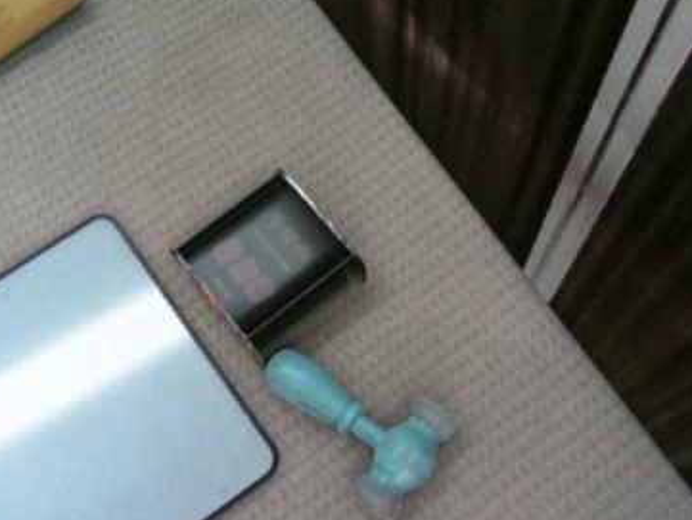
(1) distance from camera to the spot at 204,260 in millimetres? Format: JSON
Solution: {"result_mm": 574}
(2) Work out how far the turquoise toy hammer located at 322,400 is from the camera's viewpoint. Give it in millimetres. Format: JSON
Solution: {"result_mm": 560}
(3) Please tell me the depth of the spot at 328,405 as seen from the camera. Give it in millimetres. Format: JSON
Solution: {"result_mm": 559}
(4) Depth estimate for the spot at 135,428, please. Give it in millimetres. Format: JSON
Solution: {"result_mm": 581}
